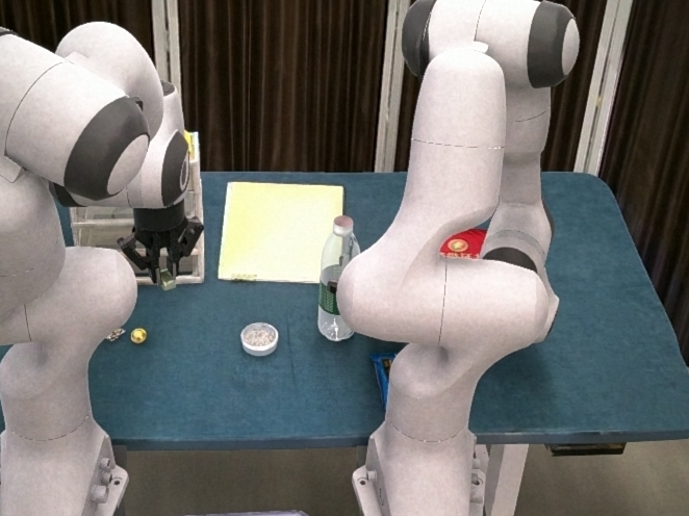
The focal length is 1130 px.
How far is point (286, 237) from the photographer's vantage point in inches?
80.02

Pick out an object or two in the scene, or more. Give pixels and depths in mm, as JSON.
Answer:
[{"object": "yellow paper folder", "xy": [261, 227], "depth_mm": 2053}]

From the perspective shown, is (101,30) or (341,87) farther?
(341,87)

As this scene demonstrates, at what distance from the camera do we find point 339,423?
5.533 feet

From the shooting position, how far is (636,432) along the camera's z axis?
5.598 feet

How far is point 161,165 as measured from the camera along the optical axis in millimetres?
1447

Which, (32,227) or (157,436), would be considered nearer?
(32,227)

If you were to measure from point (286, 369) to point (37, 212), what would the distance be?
2.404 ft

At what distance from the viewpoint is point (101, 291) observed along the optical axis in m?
1.320

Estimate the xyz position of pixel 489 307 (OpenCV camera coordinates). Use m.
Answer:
(0.170, 0.058, 1.324)

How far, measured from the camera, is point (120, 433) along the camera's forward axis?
165.2 centimetres

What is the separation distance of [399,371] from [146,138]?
0.505 m

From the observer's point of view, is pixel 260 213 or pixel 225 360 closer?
pixel 225 360

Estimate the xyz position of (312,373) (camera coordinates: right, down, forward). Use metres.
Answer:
(-0.050, 0.182, 1.767)

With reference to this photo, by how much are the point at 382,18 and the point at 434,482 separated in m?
1.261

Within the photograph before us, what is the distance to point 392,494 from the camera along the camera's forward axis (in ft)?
4.828

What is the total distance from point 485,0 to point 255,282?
29.40 inches

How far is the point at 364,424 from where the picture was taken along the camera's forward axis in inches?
66.42
